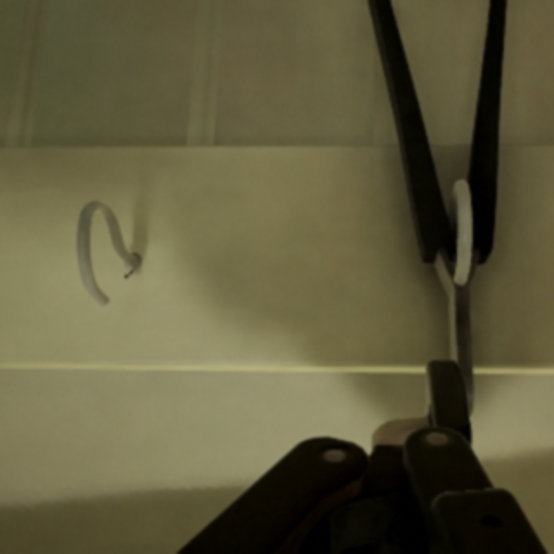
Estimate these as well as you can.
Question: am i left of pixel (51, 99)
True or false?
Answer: False.

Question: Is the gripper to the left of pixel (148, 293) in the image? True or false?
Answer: False.

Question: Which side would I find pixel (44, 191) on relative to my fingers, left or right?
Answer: Left.

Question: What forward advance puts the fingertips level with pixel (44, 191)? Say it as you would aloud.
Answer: Twelve centimetres.

